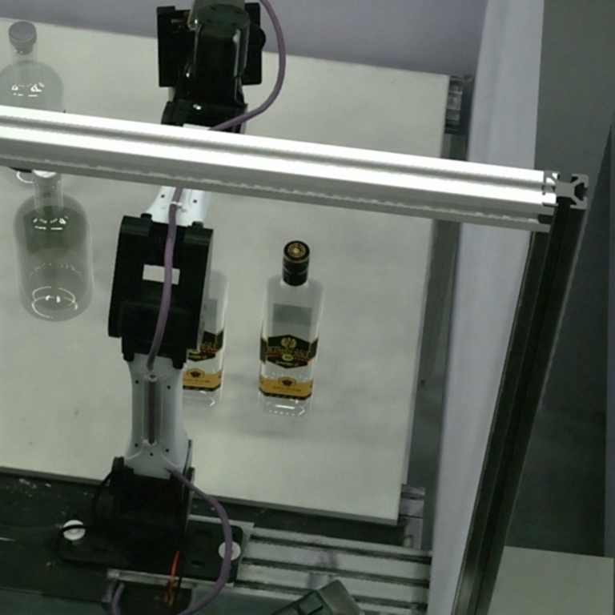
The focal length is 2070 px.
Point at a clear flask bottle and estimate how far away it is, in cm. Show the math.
Pixel: (57, 283)
Edges: (13, 252), (91, 245)
Span in pixels = √((91 − 13)² + (252 − 245)²) = 78 px
Actual span ≈ 9.1 cm
Distance from the camera = focal length × actual span / span in pixels = 2070 × 9.1 / 78 = 241.5 cm
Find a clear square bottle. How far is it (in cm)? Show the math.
Pixel: (293, 350)
Edges: (260, 336), (318, 343)
Span in pixels = √((318 − 260)² + (343 − 336)²) = 58 px
Actual span ≈ 6.6 cm
Distance from the camera = focal length × actual span / span in pixels = 2070 × 6.6 / 58 = 235.6 cm
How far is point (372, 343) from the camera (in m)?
2.523
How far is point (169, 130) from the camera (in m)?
1.385
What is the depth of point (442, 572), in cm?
207.7
